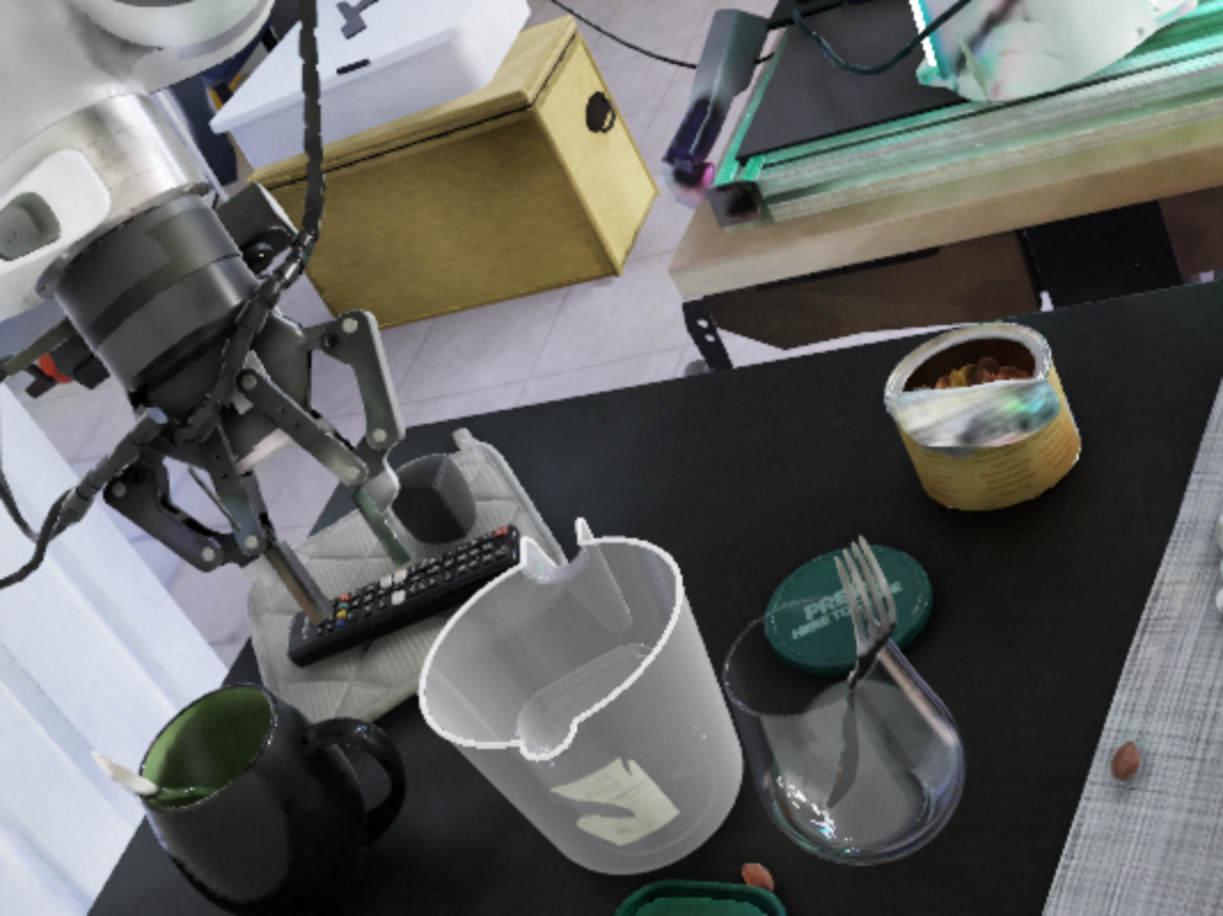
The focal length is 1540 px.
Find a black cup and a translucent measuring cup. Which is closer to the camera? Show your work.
Black cup: pixel (241, 743), depth: about 87.5 cm
Translucent measuring cup: pixel (672, 731), depth: about 69.3 cm
Depths: 69.3 < 87.5
Closer to the camera: translucent measuring cup
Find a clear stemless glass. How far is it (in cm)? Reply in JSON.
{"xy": [788, 690], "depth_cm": 70.6}
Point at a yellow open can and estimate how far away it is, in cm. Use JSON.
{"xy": [999, 424], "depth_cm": 77.4}
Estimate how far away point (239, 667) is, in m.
1.06
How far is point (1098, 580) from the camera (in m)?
0.74
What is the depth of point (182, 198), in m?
0.64
